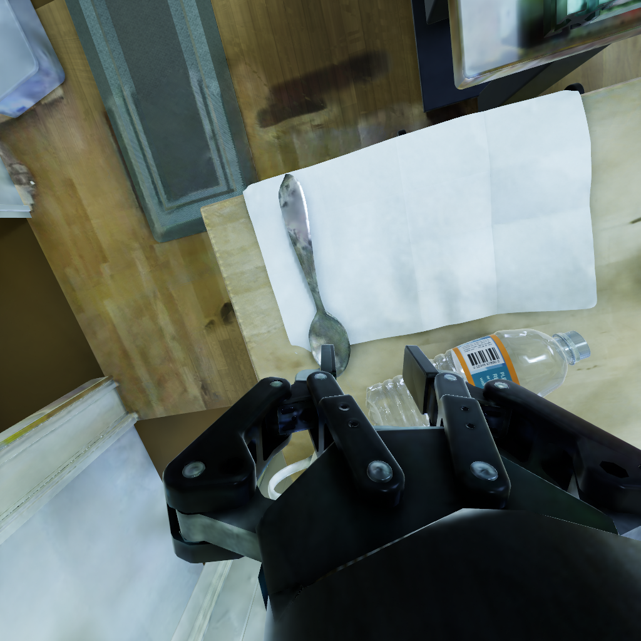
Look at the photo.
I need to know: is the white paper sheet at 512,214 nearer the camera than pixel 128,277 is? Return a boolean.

true

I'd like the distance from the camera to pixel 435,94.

874 mm

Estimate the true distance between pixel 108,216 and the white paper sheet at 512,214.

1492 mm

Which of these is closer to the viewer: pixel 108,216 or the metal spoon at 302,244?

the metal spoon at 302,244

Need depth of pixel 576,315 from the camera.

284 mm

